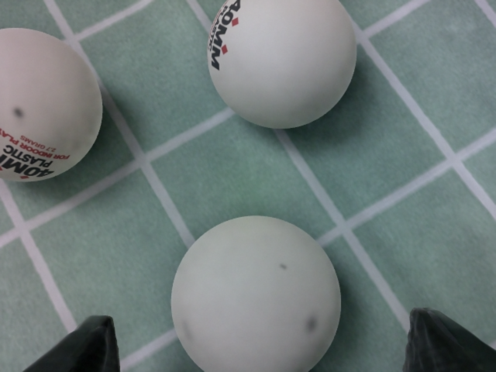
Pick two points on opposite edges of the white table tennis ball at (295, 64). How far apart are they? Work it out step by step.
True size ≈ 3.8 cm
Opposite edges: (207, 64), (355, 64)
Size in the image = 355 - 207 = 148 px
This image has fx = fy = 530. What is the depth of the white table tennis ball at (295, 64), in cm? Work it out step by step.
Depth = focal length * true size / size in the image = 530 * 3.8 / 148 = 13.6 cm
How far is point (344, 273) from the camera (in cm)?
14.7
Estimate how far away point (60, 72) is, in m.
0.13
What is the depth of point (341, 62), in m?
0.13
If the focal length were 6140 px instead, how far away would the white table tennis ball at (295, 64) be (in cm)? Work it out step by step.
Depth = focal length * true size / size in the image = 6140 * 3.8 / 148 = 157.6 cm
